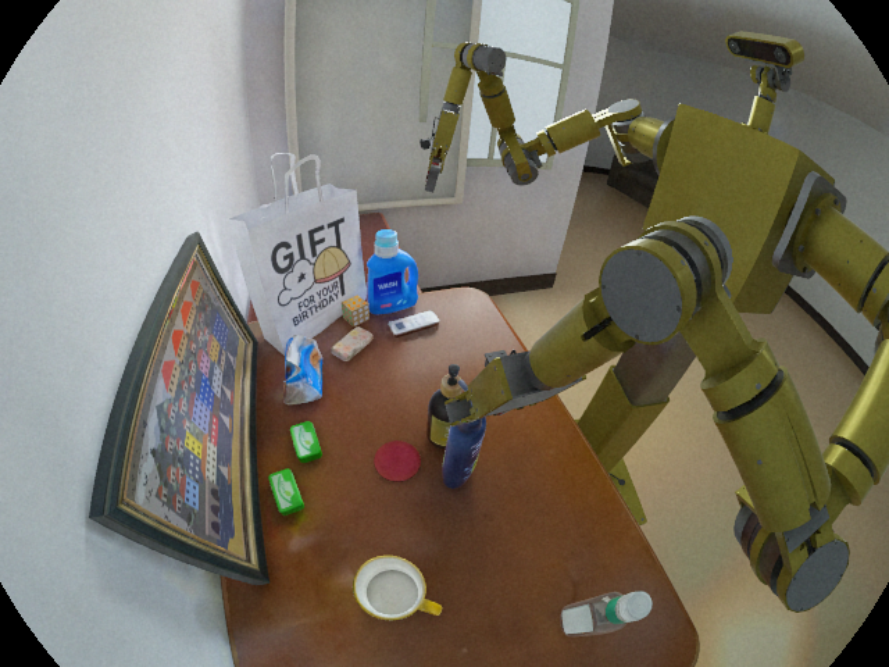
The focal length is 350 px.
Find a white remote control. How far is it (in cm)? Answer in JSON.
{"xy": [413, 324], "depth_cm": 94.0}
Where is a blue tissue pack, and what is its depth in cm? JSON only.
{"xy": [309, 377], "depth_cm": 71.8}
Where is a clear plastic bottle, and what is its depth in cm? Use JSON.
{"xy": [595, 621], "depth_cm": 33.1}
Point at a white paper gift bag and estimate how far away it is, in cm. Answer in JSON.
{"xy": [307, 252], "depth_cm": 77.2}
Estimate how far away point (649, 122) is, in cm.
61.9
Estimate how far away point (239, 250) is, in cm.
69.4
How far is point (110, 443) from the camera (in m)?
0.245
